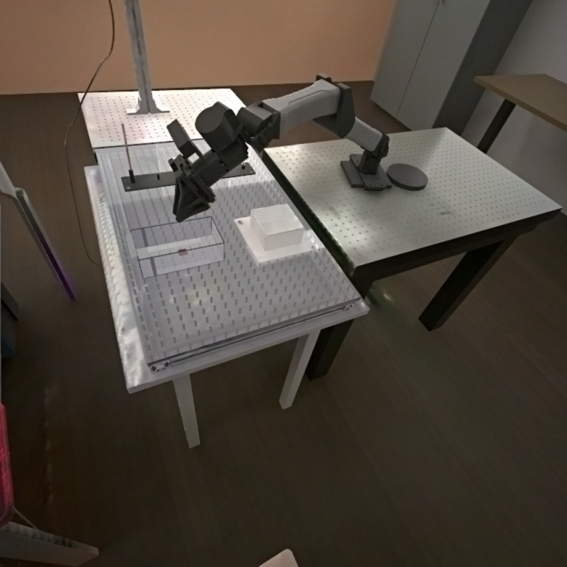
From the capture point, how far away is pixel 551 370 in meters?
1.719

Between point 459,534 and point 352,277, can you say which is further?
point 459,534

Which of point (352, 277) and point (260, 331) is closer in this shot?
point (260, 331)

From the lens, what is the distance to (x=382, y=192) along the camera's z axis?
113.1cm

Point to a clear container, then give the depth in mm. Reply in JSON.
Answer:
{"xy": [203, 244], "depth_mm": 883}

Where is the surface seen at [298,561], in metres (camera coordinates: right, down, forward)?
(0.048, 0.882, 1.100)

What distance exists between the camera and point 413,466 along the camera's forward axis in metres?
1.335

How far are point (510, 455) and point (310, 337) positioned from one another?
3.570ft

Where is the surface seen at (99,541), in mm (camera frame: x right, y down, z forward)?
(-567, 794, 1067)

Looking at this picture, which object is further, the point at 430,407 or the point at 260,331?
the point at 430,407

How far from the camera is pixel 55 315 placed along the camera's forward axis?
1.551 metres

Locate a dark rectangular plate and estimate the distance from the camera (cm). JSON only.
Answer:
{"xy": [163, 181], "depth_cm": 102.6}

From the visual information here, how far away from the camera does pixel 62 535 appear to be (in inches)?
41.91

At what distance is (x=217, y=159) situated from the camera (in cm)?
68.1

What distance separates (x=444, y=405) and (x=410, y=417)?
181 millimetres

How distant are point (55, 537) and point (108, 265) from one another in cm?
62.8

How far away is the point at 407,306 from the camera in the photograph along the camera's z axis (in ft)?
6.135

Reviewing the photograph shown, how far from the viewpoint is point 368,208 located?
106.1cm

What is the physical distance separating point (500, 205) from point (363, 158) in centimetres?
50.0

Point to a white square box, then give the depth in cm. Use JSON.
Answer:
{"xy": [266, 230], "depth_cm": 94.4}
